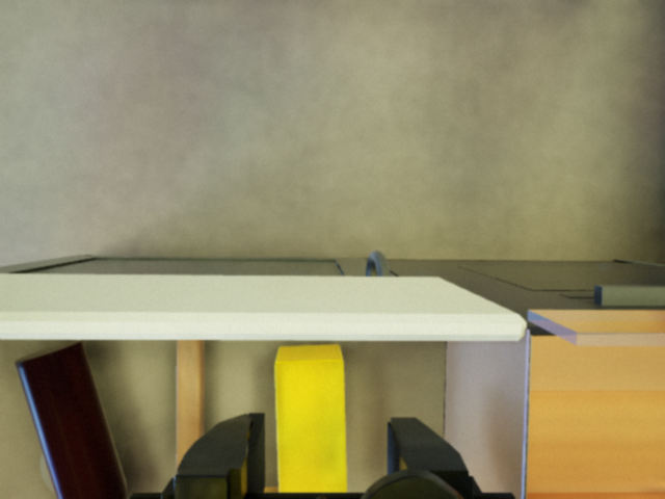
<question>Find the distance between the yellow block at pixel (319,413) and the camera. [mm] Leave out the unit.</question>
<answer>220</answer>
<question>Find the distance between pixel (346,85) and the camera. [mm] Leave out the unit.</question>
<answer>683</answer>
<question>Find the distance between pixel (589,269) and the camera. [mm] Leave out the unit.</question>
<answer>548</answer>
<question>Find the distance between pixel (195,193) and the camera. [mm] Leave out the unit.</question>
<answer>683</answer>
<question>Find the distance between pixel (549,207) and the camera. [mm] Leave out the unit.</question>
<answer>701</answer>
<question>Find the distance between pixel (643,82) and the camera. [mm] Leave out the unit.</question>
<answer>697</answer>
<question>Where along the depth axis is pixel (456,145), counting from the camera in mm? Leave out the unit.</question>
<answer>692</answer>
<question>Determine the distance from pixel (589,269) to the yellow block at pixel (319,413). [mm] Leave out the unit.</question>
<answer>425</answer>
